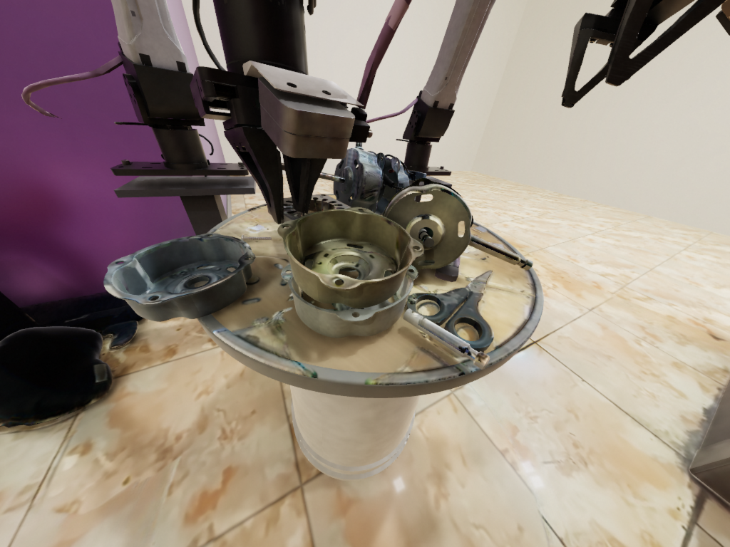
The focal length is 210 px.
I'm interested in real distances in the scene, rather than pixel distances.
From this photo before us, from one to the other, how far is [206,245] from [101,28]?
64.0 centimetres

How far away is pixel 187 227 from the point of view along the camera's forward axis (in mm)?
667

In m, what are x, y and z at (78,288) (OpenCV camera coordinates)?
(-0.841, 0.045, 0.627)

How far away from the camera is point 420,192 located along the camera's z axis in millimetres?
176

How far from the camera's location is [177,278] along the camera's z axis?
182 millimetres

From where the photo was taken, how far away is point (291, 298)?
0.174 meters

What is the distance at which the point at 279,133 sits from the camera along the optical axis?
11.0 cm

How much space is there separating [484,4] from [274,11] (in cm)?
42.1

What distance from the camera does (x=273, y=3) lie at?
5.06 inches

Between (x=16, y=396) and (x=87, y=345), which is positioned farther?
(x=87, y=345)

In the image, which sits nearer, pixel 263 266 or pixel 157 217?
pixel 263 266

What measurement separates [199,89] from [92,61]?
63.7cm

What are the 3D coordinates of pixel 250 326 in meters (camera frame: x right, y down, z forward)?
(-0.080, 0.037, 0.149)

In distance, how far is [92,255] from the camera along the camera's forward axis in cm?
60.0

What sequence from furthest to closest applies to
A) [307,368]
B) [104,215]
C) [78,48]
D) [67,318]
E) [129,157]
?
[67,318]
[104,215]
[129,157]
[78,48]
[307,368]

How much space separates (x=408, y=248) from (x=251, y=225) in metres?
0.228

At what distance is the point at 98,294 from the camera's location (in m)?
0.651
